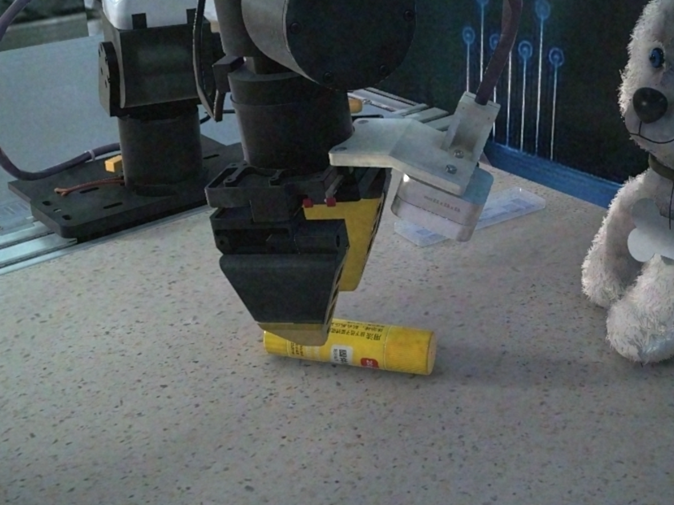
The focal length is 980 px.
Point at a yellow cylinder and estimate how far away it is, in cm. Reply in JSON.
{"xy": [413, 354], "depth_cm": 54.4}
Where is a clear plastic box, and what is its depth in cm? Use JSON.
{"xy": [507, 202], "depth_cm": 76.4}
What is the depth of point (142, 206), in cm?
74.2
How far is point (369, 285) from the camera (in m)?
0.657
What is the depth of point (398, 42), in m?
0.402
